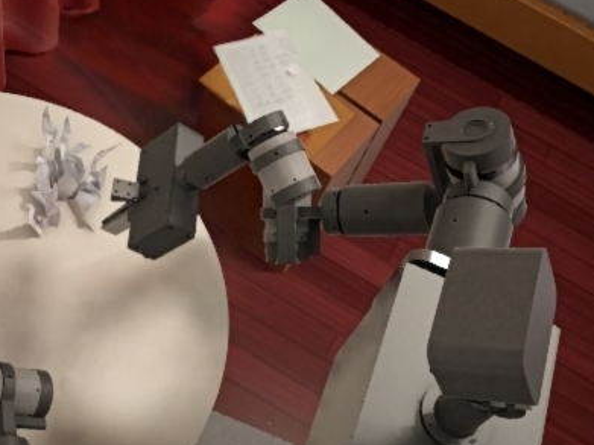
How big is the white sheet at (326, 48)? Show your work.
Actual size ≈ 26.9 cm
Opposite edges: (279, 4), (355, 75)
Apparent size = √((355 − 279)² + (75 − 4)²) = 104 px
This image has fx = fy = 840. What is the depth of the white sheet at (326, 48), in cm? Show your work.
Depth = focal length × actual size ÷ apparent size = 840 × 26.9 ÷ 104 = 217.3 cm
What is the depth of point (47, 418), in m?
1.170
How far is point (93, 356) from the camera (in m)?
1.229
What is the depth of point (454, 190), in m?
1.020
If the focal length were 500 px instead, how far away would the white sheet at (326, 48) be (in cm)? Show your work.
Depth = focal length × actual size ÷ apparent size = 500 × 26.9 ÷ 104 = 129.3 cm
